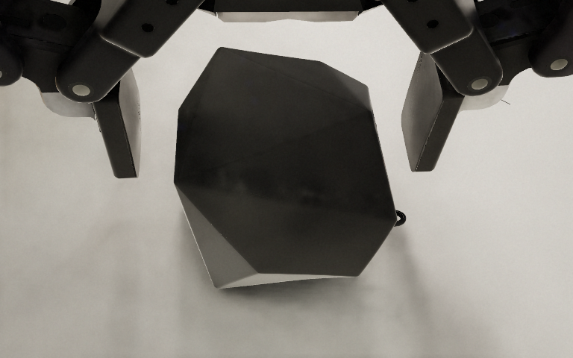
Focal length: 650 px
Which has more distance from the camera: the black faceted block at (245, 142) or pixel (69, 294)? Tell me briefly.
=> Pixel (69, 294).
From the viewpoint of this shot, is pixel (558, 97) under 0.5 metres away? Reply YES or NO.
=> YES.
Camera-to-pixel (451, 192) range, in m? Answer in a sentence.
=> It's roughly 0.229 metres from the lens.
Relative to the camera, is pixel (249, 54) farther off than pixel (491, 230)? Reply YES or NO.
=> NO.
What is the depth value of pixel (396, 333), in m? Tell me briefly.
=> Roughly 0.199 metres from the viewpoint.
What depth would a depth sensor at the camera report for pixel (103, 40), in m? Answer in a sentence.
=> I'd say 0.140 metres.
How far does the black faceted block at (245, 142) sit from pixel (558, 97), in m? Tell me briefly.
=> Looks like 0.146 metres.
